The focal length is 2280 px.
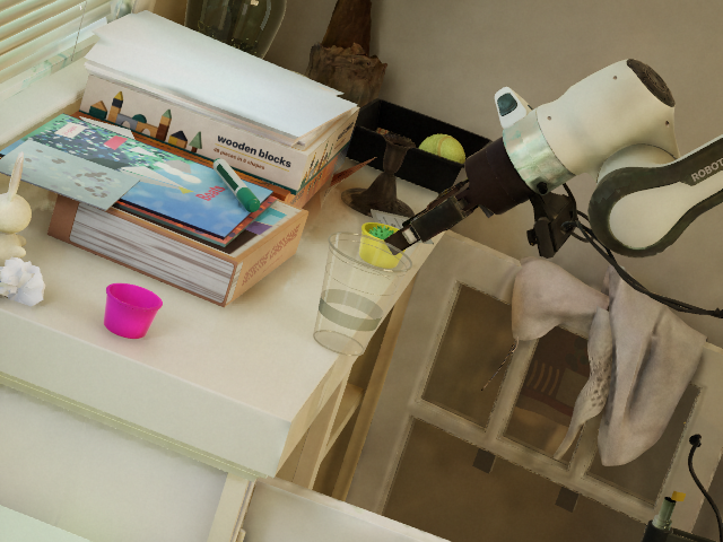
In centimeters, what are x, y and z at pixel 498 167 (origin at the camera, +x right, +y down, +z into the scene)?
(15.1, -11.4, 251.4)

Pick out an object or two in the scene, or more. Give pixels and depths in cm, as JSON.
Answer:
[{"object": "clear plastic cup", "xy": [371, 272], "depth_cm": 226.8}, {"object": "papers", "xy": [260, 102], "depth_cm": 264.3}, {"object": "illustrated booklet", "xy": [98, 189], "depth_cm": 235.9}, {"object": "white cloth", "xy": [647, 373], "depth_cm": 304.3}]

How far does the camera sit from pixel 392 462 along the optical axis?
3256mm

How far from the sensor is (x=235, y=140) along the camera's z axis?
8.462ft

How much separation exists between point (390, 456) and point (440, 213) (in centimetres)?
81.6

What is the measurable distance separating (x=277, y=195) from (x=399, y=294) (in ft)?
0.732

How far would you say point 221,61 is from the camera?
108.58 inches

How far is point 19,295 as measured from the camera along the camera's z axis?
2182mm

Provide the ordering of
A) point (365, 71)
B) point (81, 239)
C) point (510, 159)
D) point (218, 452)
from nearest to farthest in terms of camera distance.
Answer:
point (218, 452)
point (81, 239)
point (510, 159)
point (365, 71)

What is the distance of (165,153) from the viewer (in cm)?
254.3

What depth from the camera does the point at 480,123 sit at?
316.7 centimetres

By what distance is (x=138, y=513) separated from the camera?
222.4 centimetres

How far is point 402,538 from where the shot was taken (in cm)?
222.5

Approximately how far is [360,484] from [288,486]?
104.5 cm

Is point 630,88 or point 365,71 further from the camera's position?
point 365,71

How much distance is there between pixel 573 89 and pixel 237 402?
596 millimetres

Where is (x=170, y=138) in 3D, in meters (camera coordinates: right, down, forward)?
(-0.218, -0.151, 2.596)

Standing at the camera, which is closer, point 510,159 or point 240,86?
point 510,159
